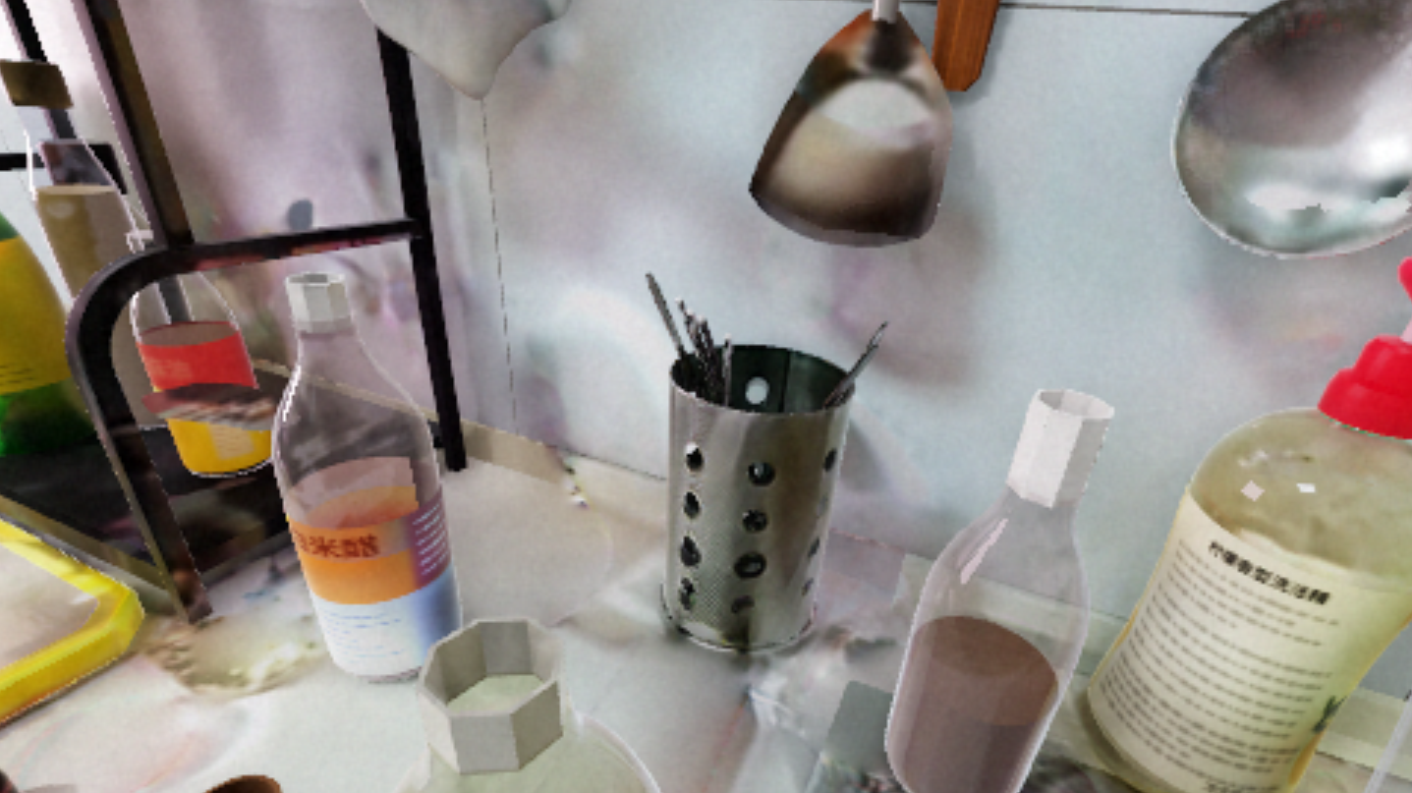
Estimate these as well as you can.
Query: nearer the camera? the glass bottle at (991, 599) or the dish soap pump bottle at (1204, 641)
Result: glass bottle
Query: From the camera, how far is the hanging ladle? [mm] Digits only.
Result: 266
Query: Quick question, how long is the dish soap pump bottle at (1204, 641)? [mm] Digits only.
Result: 187
